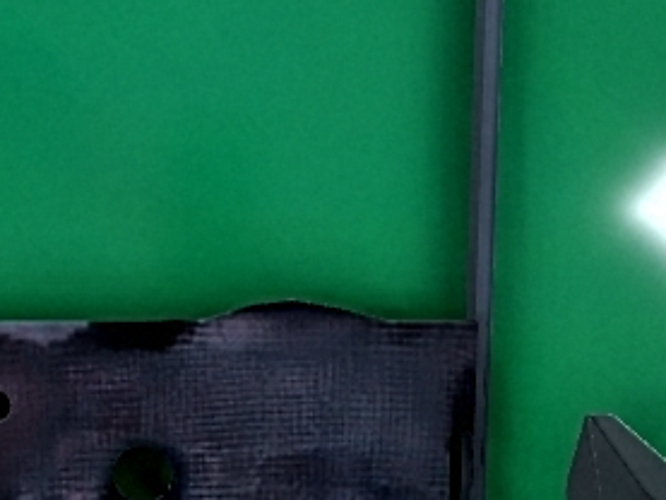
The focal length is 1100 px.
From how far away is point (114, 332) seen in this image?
13.4 cm

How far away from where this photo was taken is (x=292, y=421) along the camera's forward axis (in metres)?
0.137

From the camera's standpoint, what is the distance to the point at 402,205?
0.142 meters

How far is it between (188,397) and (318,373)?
1.7 centimetres

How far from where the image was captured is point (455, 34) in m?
0.140

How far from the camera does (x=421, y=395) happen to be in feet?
0.453

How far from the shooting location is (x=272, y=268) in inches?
5.59

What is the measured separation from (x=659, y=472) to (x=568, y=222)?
0.128 ft

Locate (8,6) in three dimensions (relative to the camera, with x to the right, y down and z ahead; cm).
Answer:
(-4.0, -3.0, 13.5)

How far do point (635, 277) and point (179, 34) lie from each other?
66mm

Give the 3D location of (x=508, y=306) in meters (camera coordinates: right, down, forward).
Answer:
(0.023, 0.007, 0.145)

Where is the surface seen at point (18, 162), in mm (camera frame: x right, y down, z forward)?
(-40, -11, 138)

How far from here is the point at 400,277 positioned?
0.143 metres

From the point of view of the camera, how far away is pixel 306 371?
0.136 metres

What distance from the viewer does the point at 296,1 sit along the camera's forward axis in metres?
0.138
